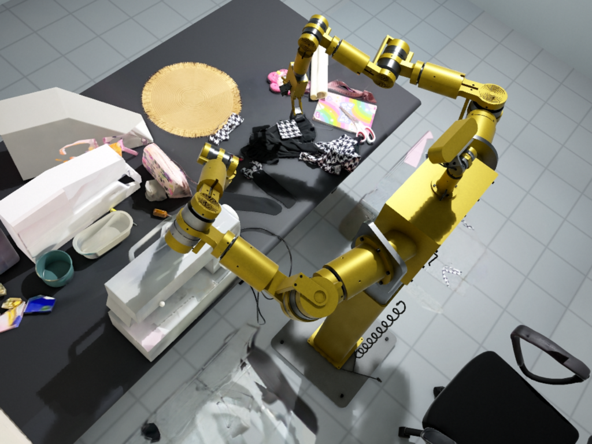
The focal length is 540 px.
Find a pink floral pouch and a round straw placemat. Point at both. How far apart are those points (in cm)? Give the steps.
Pink floral pouch: at (162, 176), depth ~ 181.4 cm
Round straw placemat: at (193, 108), depth ~ 208.7 cm
Offset across the image ~ 28.9 cm
Depth offset = 208.7 - 181.4 = 27.3 cm
Distance = sqrt(offset across the image**2 + depth offset**2) = sqrt(28.9**2 + 27.3**2) = 39.8 cm
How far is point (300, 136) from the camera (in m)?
2.082
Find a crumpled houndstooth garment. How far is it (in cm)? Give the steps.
Location: (338, 152)
Edge pixels: (300, 154), (359, 154)
Span in pixels = 359 - 300 = 59 px
Physical span ~ 23.1 cm
Depth = focal length * physical span / span in pixels = 540 * 23.1 / 59 = 211.4 cm
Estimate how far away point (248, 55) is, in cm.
227.9
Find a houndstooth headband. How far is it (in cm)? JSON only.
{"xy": [236, 119], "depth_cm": 209.1}
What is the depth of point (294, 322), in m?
2.527
